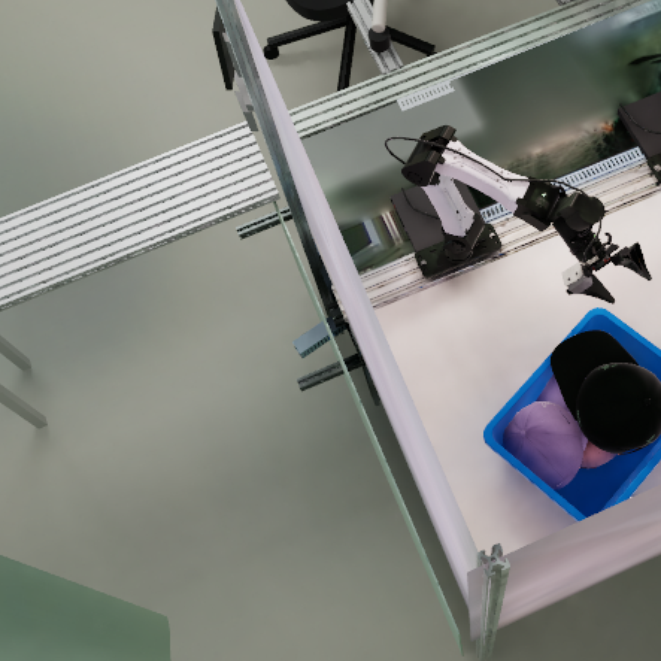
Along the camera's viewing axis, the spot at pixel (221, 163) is 2.50 m out.
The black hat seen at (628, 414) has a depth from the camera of 1.91 m.
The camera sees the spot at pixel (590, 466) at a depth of 2.05 m.
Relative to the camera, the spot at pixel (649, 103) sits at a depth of 2.38 m.
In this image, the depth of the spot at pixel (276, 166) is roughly 2.16 m.
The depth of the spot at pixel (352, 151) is 2.47 m.
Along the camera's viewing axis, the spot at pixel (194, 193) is 2.48 m out.
